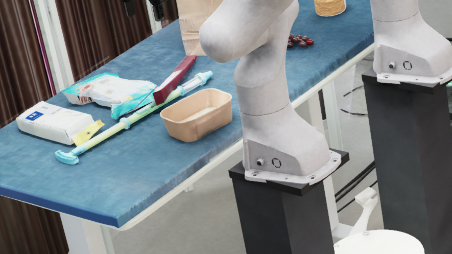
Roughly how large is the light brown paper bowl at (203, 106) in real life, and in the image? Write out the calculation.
Real size ≈ 16.8 cm
Opposite edges: (167, 130), (231, 98)
Size in pixels = √((231 - 167)² + (130 - 98)²) = 72 px
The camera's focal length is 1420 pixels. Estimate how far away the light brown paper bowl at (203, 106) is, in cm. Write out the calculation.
Depth = focal length × real size / size in pixels = 1420 × 16.8 / 72 = 331.3 cm
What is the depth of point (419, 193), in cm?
350.0
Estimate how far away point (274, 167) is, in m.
3.052
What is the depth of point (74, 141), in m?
3.393
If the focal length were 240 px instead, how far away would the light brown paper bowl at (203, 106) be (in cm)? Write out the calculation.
Depth = focal length × real size / size in pixels = 240 × 16.8 / 72 = 56.0 cm
